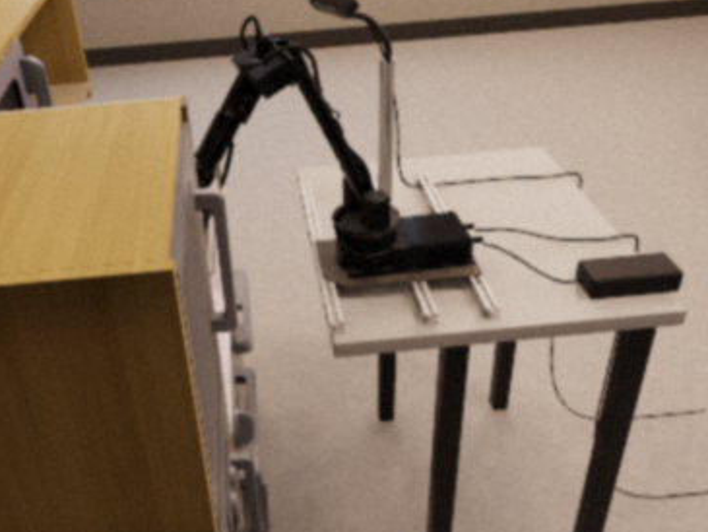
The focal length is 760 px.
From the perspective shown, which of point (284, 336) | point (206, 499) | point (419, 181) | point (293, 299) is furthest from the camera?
point (293, 299)

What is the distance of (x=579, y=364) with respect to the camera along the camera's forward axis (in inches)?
78.21

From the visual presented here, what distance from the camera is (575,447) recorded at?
5.753ft

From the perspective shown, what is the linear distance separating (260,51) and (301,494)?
3.415 ft

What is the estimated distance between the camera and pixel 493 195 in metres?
1.371

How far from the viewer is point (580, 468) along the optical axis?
170.3 centimetres

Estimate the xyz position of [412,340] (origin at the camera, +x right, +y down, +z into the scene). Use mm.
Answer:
(77, 101, 1045)

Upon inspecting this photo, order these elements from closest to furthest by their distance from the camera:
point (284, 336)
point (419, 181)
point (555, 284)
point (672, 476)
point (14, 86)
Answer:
point (14, 86)
point (555, 284)
point (419, 181)
point (672, 476)
point (284, 336)

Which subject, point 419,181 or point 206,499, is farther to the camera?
point 419,181

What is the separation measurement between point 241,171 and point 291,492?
5.135ft

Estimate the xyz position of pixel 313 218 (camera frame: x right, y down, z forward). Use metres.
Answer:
(-0.071, -0.081, 1.281)

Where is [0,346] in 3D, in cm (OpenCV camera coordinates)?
(-22.8, 5.2, 47.0)

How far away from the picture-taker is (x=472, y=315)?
1.081 m

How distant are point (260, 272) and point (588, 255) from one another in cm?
129.7

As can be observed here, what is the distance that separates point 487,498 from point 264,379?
61.7cm

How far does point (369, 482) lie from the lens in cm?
166.0

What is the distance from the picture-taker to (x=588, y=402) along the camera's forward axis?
6.140 feet

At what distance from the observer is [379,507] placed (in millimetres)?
1606

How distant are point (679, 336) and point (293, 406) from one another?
3.375ft

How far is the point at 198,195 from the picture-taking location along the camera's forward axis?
690 mm

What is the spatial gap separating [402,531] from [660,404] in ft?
2.367

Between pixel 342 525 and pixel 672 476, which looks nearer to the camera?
pixel 342 525
